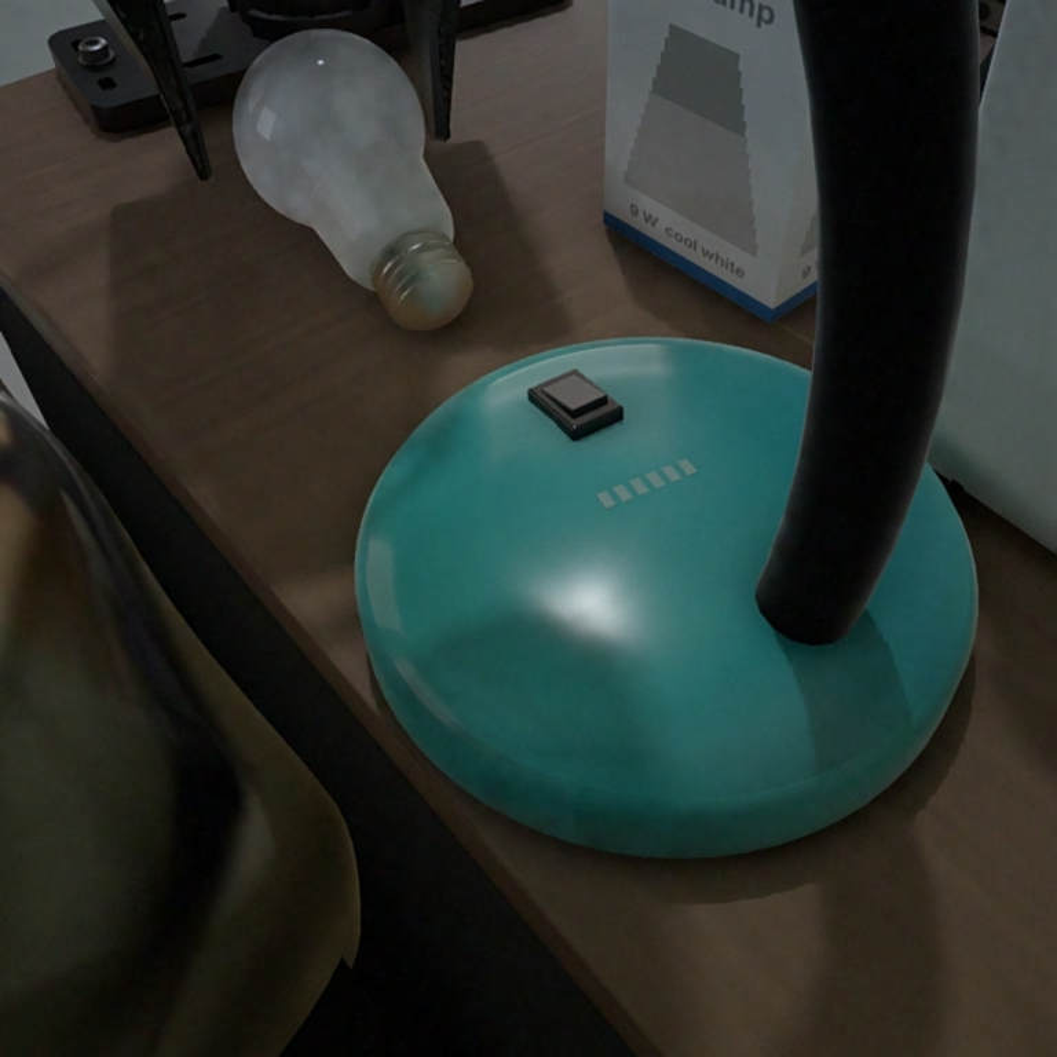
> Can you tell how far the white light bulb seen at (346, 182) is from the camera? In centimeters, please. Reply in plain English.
The distance between the lens and the white light bulb seen at (346, 182) is 30.5 cm.
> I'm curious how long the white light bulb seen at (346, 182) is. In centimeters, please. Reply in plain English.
At full length, the white light bulb seen at (346, 182) measures close to 7.8 cm.
